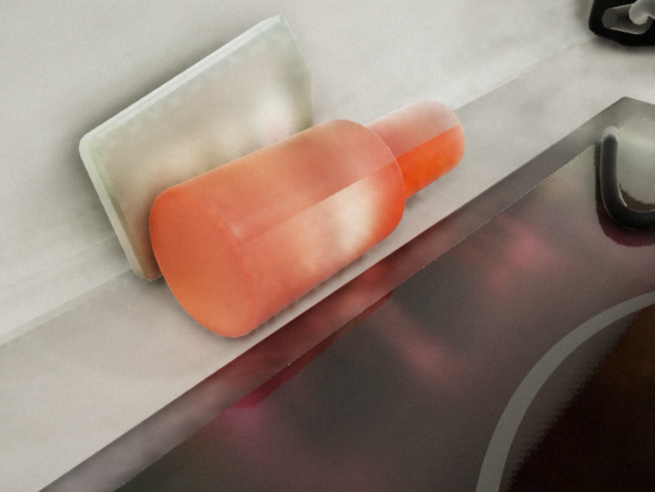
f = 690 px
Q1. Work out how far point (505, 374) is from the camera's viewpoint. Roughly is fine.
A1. 12 cm

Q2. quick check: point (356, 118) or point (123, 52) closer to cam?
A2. point (123, 52)

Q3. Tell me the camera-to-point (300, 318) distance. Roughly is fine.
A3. 13 cm

